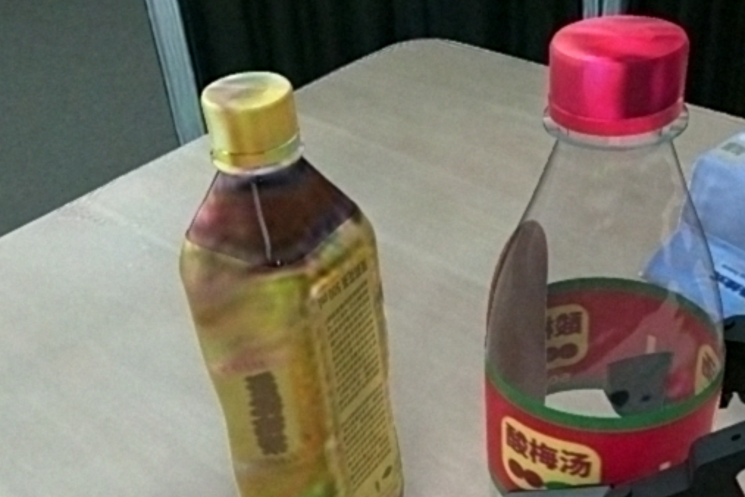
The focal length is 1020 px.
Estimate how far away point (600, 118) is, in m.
0.22
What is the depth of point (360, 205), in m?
0.69
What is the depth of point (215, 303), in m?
0.36
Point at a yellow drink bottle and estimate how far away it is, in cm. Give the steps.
Location: (307, 412)
Edge pixels: (207, 373), (389, 346)
Size in pixels = √((389 − 207)² + (373 − 346)²) = 184 px
Real size ≈ 7.1 cm
Distance from the camera = focal length × real size ÷ size in pixels = 1020 × 7.1 ÷ 184 = 39.4 cm
